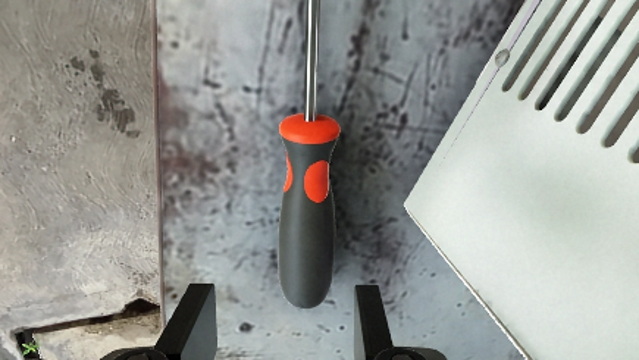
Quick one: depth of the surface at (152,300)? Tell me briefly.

The surface at (152,300) sits 1.267 metres from the camera.

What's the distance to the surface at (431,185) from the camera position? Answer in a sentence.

Seen from the camera, the surface at (431,185) lies at a depth of 0.262 metres.

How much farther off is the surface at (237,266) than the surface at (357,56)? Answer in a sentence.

The depth of the surface at (237,266) minus the depth of the surface at (357,56) comes out to 0.045 metres.

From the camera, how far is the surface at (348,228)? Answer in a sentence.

The camera sees the surface at (348,228) at a depth of 0.305 metres.

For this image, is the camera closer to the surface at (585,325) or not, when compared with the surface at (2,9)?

yes

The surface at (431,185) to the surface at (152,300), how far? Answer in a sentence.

The estimated distance from the surface at (152,300) to the surface at (431,185) is 1.127 metres.

